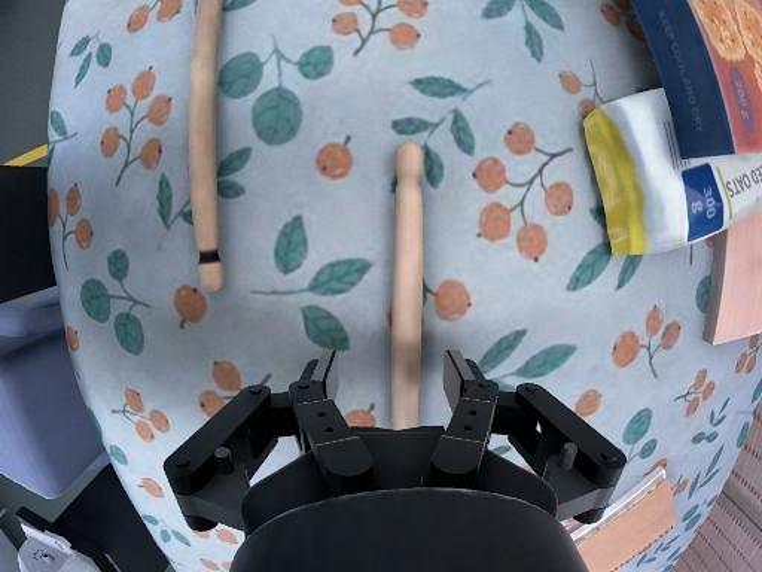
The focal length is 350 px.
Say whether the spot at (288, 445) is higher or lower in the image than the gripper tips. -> Lower.
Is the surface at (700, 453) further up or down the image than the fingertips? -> Down.
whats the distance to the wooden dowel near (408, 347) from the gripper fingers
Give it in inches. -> About 0.8 inches.
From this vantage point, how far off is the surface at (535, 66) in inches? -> About 6.9 inches.
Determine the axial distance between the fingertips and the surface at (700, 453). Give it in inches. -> About 1.4 inches.
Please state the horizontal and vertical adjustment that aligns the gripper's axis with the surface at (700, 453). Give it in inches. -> 13.4 inches right, 5.9 inches down.
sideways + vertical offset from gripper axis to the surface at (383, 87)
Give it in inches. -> 0.2 inches left, 6.0 inches up.
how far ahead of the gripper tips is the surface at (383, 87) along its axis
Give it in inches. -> About 1.4 inches.
